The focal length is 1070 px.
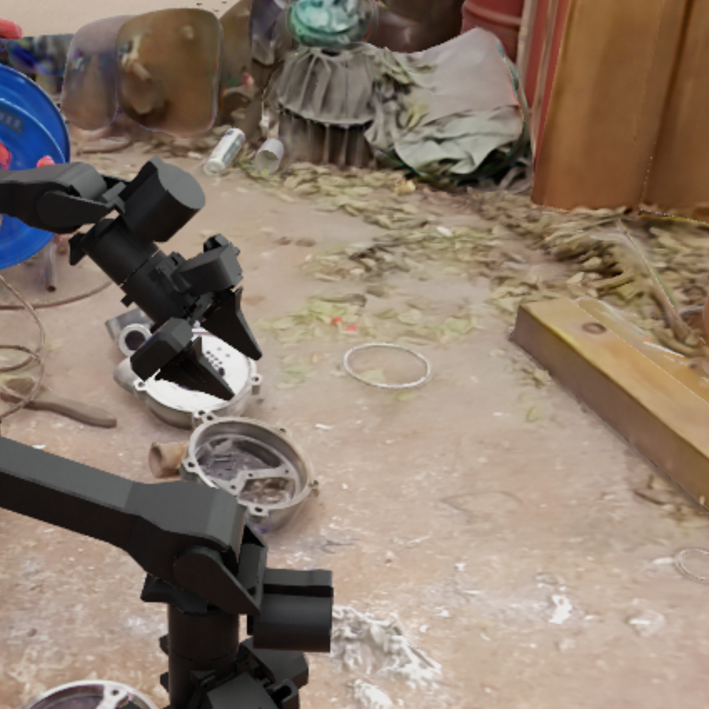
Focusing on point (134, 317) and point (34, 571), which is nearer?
point (34, 571)

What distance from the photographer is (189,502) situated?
802 mm

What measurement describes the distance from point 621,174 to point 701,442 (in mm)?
1077

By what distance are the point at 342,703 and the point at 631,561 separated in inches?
17.67

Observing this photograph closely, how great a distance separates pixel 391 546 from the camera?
1.332 metres

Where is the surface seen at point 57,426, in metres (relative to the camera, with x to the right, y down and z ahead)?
(-0.417, 0.101, 1.499)

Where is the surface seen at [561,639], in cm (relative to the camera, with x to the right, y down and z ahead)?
(23.4, 32.3, 121.3)

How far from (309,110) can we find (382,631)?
161.0 centimetres

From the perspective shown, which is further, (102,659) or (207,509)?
(102,659)

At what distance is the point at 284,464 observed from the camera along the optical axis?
4.613ft

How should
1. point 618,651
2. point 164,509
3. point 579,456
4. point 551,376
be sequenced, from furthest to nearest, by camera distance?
point 551,376, point 579,456, point 618,651, point 164,509

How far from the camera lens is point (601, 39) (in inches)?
89.28

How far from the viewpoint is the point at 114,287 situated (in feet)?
6.238

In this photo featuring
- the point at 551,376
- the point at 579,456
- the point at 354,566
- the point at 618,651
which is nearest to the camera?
the point at 618,651

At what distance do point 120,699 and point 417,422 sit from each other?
675mm

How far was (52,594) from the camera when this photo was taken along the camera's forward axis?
1.202 m

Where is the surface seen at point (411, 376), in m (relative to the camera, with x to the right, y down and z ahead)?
(0.091, 0.035, 1.717)

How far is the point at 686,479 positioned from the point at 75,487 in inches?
38.02

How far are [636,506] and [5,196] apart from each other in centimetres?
90.8

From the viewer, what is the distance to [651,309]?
201.7cm

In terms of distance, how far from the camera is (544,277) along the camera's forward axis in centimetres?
210.9

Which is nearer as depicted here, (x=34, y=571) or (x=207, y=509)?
(x=207, y=509)

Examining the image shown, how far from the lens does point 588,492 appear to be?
1.474 meters
